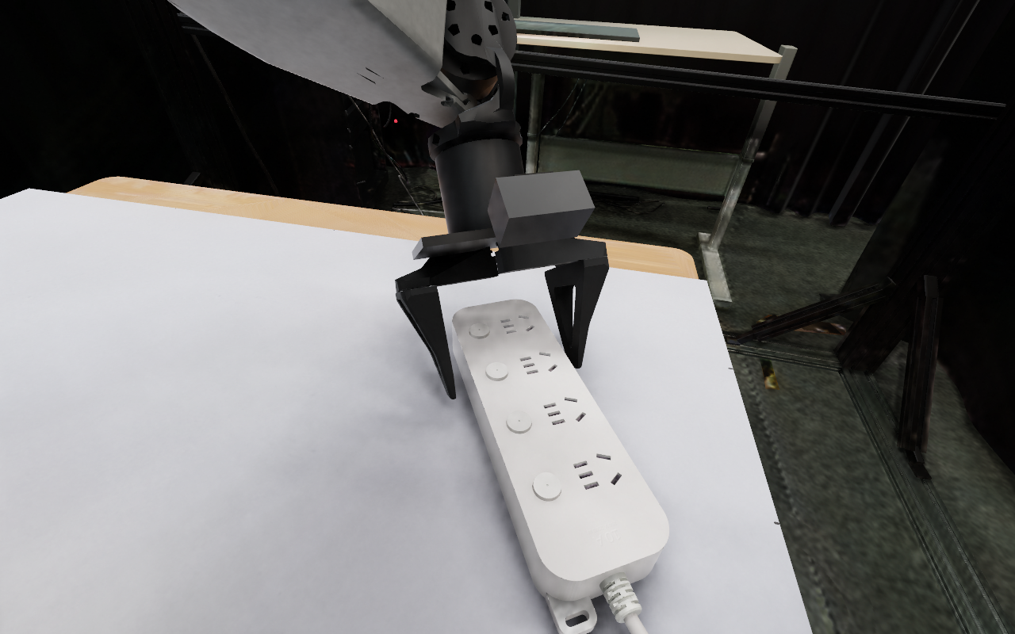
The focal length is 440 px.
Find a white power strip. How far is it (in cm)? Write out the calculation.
Position in the image: (519, 380)
Edges: (513, 299), (623, 618)
Span in the image = √((623 − 513)² + (618 − 299)²) = 337 px
Actual span ≈ 21.2 cm
Distance from the camera = focal length × actual span ÷ span in the image = 440 × 21.2 ÷ 337 = 27.7 cm
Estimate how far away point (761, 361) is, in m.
1.29
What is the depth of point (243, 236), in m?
0.47
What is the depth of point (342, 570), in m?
0.22
